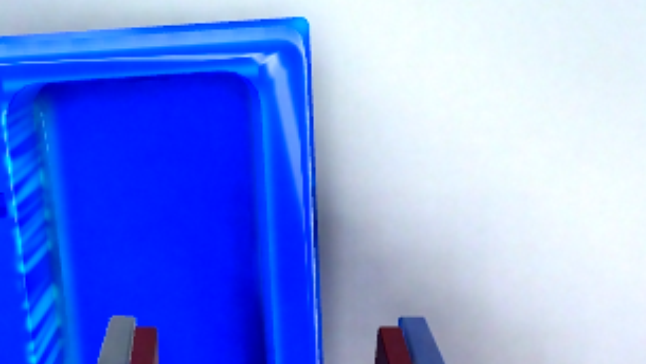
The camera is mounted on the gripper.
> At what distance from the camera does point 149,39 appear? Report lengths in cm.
18.8 cm
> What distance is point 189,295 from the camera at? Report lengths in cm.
20.9 cm
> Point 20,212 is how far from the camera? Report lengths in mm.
182 mm
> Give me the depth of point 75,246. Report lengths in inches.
8.0 in
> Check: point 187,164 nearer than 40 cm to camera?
yes
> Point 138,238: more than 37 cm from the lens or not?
no
